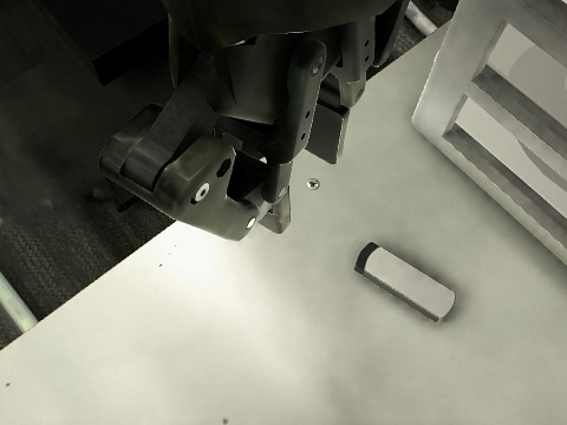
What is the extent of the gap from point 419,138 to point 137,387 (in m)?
0.215

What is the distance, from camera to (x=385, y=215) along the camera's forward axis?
32.3 cm

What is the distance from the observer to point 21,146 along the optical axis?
1.240m

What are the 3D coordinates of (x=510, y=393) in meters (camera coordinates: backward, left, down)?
(-0.283, -0.115, 0.092)

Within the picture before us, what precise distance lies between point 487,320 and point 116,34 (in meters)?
1.094

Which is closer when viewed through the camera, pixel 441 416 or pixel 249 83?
pixel 249 83

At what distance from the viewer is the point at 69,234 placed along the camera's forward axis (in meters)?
1.159

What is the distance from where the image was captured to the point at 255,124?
0.581ft

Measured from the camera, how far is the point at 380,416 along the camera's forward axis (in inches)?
10.94

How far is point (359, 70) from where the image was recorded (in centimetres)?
18.6

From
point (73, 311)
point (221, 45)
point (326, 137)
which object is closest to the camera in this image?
point (221, 45)

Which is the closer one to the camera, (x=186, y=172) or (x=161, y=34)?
(x=186, y=172)

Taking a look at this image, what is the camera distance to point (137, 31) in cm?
119.5

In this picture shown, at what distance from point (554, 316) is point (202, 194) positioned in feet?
0.782

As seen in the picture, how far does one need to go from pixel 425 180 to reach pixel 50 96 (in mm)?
1172

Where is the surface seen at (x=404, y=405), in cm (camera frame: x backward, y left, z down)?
(-28.0, -6.0, 9.6)

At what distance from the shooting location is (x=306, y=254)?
312 mm

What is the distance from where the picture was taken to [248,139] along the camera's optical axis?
0.179 meters

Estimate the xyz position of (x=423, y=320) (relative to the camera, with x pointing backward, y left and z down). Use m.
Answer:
(-0.298, -0.074, 0.057)

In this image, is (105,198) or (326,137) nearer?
(326,137)

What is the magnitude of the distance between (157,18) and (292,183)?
1006 millimetres

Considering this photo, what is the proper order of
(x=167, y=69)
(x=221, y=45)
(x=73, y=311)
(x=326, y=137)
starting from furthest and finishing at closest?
(x=167, y=69)
(x=73, y=311)
(x=326, y=137)
(x=221, y=45)

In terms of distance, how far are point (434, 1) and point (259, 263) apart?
1.321 metres
